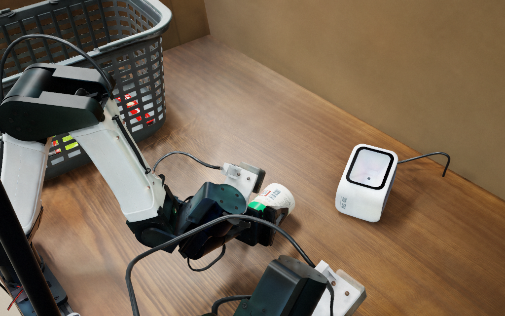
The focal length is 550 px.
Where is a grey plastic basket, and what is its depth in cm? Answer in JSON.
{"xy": [22, 16], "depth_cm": 118.4}
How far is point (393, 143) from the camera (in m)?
1.20
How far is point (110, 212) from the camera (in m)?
1.08
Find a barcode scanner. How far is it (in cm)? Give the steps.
Position in the image: (365, 161)
Opposite edges: (355, 217), (378, 147)
Span in pixels = √((378 - 355)² + (217 - 147)²) = 74 px
Physical span ≈ 14.0 cm
Distance from the camera = focal length · physical span / span in pixels = 550 · 14.0 / 74 = 104.1 cm
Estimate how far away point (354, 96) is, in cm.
125.2
